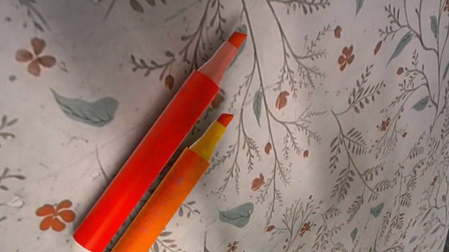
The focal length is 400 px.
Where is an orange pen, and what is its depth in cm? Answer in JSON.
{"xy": [197, 162], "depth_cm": 19.7}
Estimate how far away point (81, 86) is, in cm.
15.7
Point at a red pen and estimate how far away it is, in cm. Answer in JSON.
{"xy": [197, 100], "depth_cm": 17.9}
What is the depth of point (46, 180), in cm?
16.5
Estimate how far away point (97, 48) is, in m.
0.15
